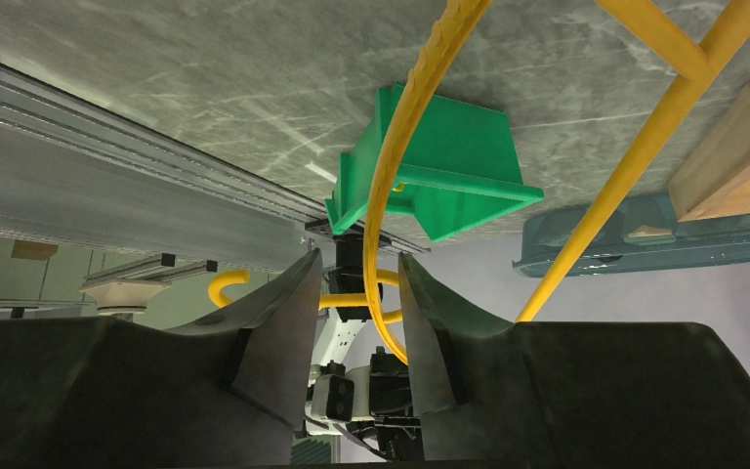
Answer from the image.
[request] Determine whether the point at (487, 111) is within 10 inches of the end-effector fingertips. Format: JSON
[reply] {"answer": true}
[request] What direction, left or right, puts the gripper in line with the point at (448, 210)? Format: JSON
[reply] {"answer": "right"}
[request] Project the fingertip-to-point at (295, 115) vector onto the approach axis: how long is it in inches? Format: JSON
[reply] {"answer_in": 6.3}
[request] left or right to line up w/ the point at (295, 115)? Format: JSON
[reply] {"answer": "left"}
